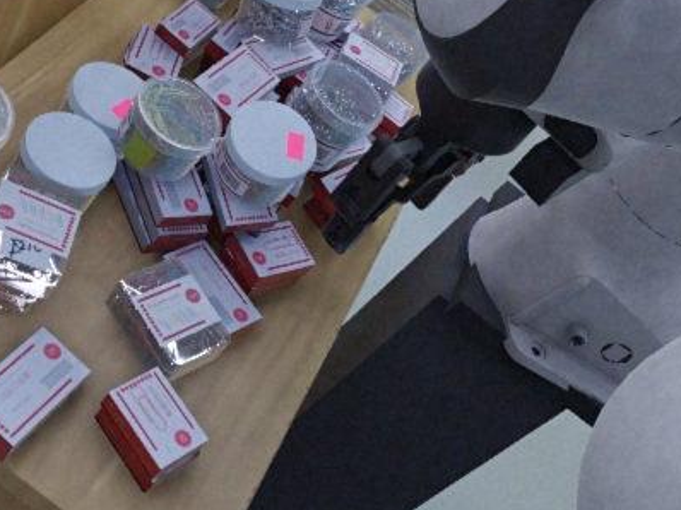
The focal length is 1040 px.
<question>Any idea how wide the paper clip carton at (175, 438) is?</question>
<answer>Approx. 40 millimeters</answer>
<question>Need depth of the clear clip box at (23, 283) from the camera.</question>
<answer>Approx. 586 millimeters</answer>
